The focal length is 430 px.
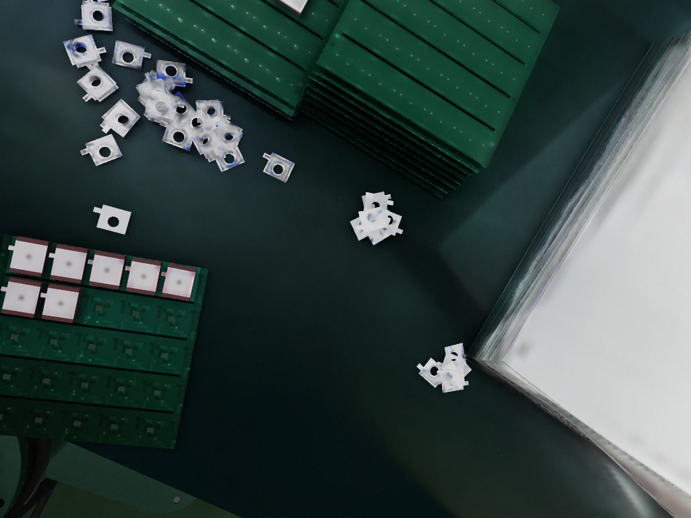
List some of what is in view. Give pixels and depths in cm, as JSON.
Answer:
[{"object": "white square sheet", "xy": [378, 222], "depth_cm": 28.3}]

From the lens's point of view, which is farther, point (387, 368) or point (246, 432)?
point (387, 368)

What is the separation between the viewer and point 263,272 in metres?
0.280

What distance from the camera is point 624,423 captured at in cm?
28.3

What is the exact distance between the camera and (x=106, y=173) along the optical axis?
0.850 ft

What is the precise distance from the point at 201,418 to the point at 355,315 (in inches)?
4.67

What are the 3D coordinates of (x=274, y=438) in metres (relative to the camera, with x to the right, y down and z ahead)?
(-0.047, 0.118, 0.284)

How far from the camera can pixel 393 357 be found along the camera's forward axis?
301mm

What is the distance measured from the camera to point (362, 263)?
29.5 centimetres

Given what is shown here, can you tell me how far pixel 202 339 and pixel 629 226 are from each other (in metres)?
0.286

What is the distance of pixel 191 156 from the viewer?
0.884 ft

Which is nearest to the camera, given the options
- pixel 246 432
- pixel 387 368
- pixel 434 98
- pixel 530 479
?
pixel 434 98

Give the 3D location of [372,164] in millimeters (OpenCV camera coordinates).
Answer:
(19, -64, 295)

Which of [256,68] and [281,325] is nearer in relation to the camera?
[256,68]

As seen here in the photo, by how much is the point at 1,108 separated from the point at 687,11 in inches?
19.69

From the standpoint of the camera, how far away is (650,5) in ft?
1.123

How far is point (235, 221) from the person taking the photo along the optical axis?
0.276m

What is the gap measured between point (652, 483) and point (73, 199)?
1.392 ft
